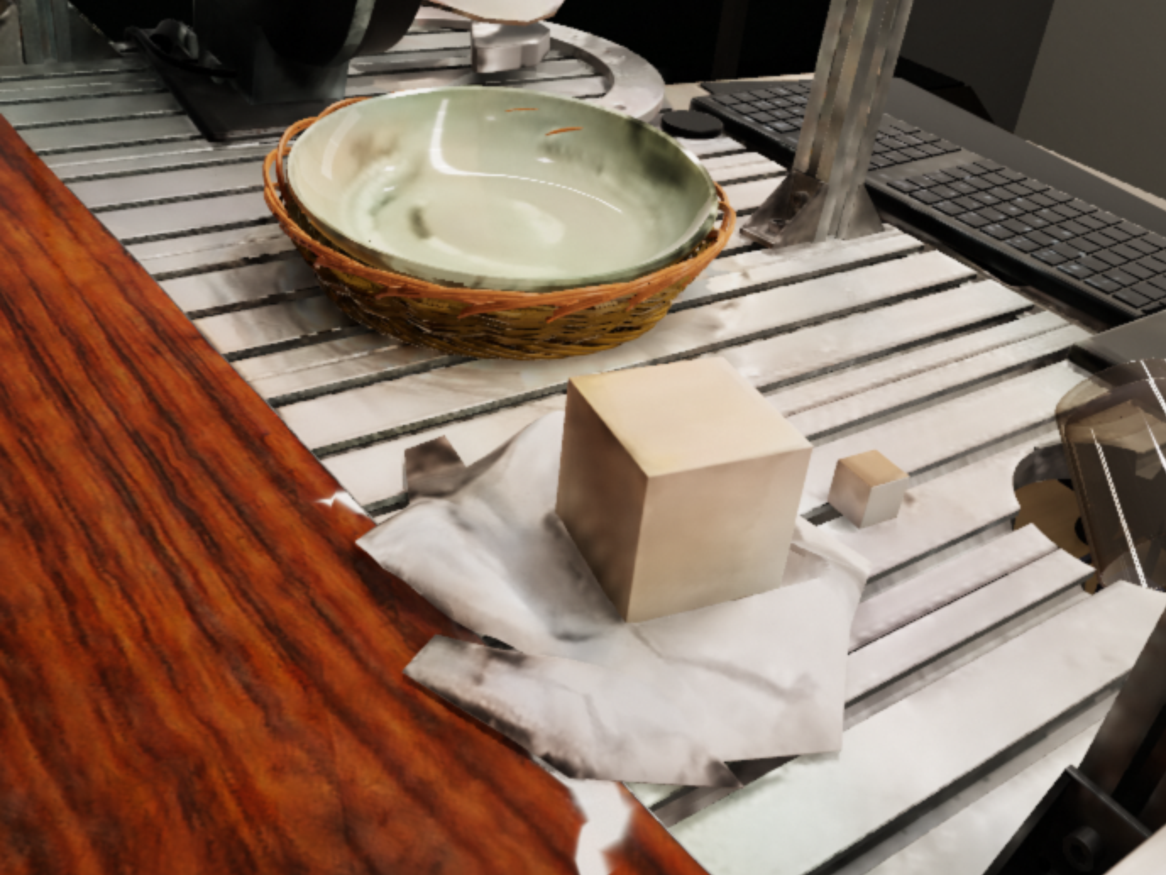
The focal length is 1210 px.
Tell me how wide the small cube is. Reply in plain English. It's about 32 mm across.
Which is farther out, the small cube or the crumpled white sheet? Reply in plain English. The farther one is the small cube.
